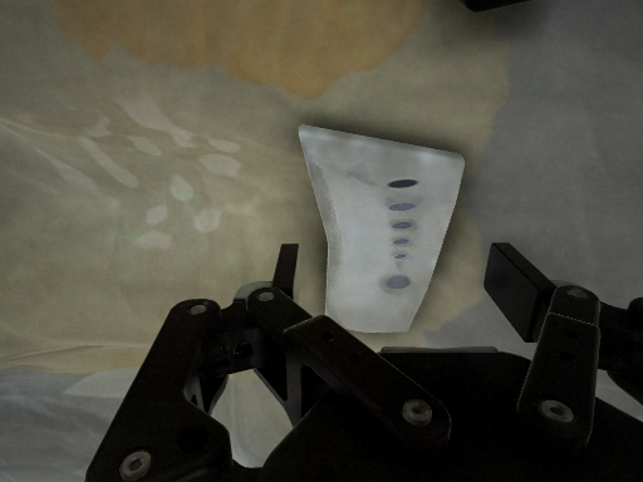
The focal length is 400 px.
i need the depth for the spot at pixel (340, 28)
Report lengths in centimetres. About 16.1 centimetres
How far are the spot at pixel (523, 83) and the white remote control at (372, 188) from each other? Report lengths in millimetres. About 73 millimetres
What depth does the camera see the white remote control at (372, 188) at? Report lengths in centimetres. About 17.4 centimetres
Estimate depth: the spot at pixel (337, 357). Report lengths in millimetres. About 85 millimetres
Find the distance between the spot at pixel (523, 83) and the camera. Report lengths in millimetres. About 159 millimetres
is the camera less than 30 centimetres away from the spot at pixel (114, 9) Yes
